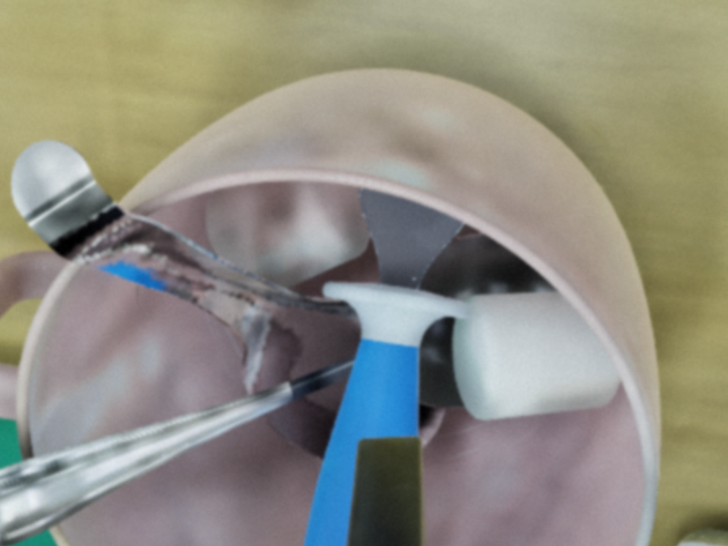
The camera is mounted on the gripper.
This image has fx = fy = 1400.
Operator: Depth estimate for the metal utensil at column 77, row 221, please.
[A] 23.5 cm [B] 33.6 cm [C] 48.1 cm
Robot: [A]
Operator: What is the direct line distance between the surface at column 590, row 195 and the metal utensil at column 77, row 221?
[A] 6.0 cm [B] 10.6 cm
Robot: [B]
Operator: the camera and the surface at column 528, row 208 less than 60 cm apart?
[A] No [B] Yes
Robot: [B]
Operator: Report the depth value at the surface at column 486, row 537.
[A] 57.1 cm [B] 33.3 cm [C] 19.5 cm [D] 11.4 cm
Robot: [B]
Operator: What depth would a depth sensor at the camera report for the surface at column 293, row 288?
[A] 17.1 cm [B] 34.6 cm
Robot: [B]
Operator: How far from the surface at column 293, row 288 is the surface at column 31, row 363?
[A] 18.5 cm [B] 8.9 cm
Robot: [B]
